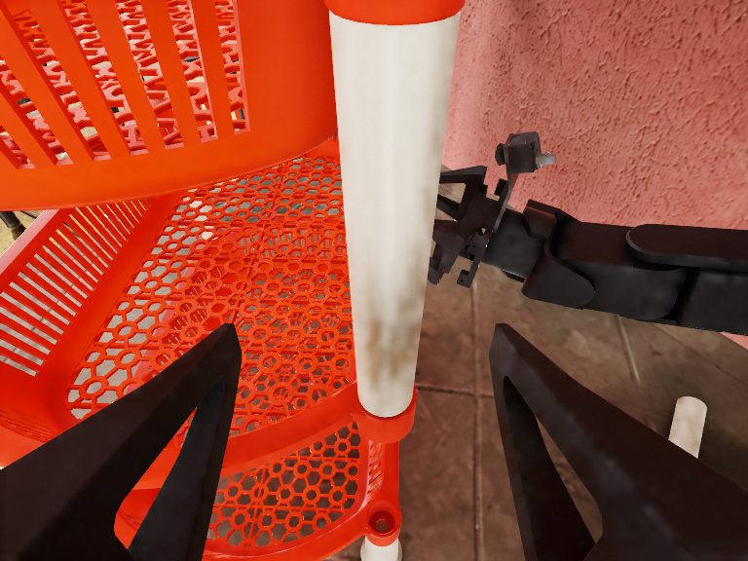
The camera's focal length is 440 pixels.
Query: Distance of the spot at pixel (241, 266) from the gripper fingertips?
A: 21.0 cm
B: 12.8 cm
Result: A: 21.0 cm
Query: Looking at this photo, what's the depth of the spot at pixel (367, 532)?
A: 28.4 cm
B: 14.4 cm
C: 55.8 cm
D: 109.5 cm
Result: A: 28.4 cm
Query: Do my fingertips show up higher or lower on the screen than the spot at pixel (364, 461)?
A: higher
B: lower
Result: A: higher
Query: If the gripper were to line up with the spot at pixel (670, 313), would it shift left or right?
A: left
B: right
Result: B: right
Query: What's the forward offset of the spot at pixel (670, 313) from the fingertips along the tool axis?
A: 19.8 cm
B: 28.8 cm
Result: A: 19.8 cm
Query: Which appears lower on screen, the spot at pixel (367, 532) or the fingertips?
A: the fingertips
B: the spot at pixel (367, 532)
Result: B: the spot at pixel (367, 532)
